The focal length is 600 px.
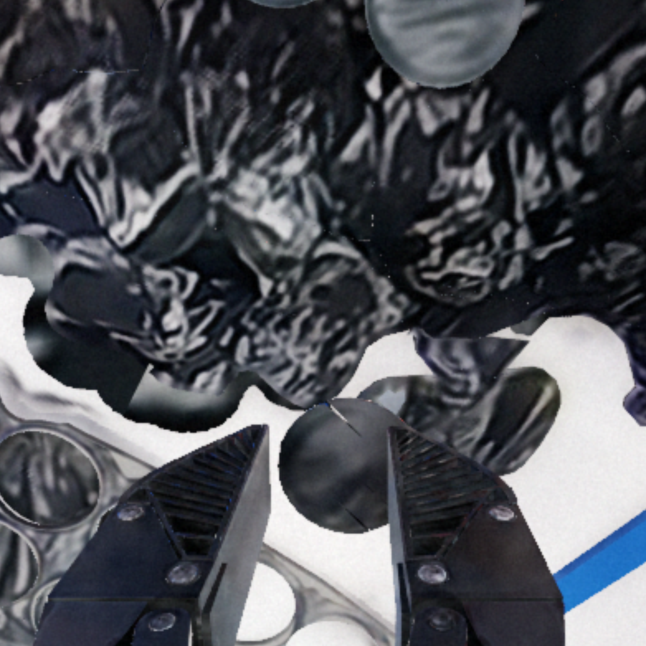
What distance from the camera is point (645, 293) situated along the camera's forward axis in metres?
0.170

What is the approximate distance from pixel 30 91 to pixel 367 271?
0.337 ft

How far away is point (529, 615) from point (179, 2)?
0.161 meters

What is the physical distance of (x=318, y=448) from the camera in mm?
158

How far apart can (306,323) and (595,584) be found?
0.455 feet

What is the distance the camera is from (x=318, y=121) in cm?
16.6

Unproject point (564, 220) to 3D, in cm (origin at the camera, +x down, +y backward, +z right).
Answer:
(-2.8, -16.4, 6.7)

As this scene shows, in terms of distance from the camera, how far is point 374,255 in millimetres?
177

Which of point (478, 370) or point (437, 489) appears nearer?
point (437, 489)

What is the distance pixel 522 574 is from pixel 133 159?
0.145 meters

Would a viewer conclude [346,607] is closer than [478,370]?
No

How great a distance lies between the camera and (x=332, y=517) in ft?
0.531

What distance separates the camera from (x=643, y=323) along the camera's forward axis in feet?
0.574

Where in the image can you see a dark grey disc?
[346, 484]

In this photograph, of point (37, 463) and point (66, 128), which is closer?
point (66, 128)

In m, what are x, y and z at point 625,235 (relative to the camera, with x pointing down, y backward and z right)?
(-0.024, -0.163, 0.085)

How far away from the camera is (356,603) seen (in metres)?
0.211

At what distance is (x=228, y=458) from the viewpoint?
0.463 ft
